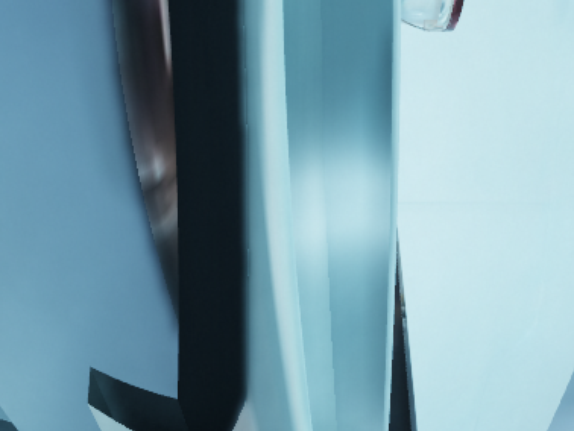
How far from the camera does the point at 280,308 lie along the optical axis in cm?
2.5

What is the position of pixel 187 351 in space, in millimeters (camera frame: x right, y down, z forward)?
(-4, 5, 18)

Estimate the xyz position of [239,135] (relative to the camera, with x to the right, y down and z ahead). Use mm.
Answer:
(-3, -5, 28)

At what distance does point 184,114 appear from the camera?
0.060 feet

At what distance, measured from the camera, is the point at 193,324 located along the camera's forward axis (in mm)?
19

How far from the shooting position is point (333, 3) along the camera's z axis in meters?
0.044

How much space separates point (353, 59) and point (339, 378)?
4.4 centimetres

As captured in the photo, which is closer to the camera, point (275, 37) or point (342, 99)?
point (275, 37)

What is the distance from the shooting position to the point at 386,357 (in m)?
0.066

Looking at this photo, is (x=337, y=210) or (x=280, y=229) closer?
(x=280, y=229)

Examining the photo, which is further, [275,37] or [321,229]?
[321,229]

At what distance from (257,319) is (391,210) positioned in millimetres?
41

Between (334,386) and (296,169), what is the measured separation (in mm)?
34

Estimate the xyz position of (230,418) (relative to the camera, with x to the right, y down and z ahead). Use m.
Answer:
(-0.003, 0.011, 0.023)

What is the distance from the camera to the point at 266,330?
0.068ft

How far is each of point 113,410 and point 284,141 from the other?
0.056ft

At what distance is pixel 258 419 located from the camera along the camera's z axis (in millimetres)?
18

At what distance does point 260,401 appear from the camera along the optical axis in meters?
0.019

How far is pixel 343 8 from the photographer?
1.77 inches
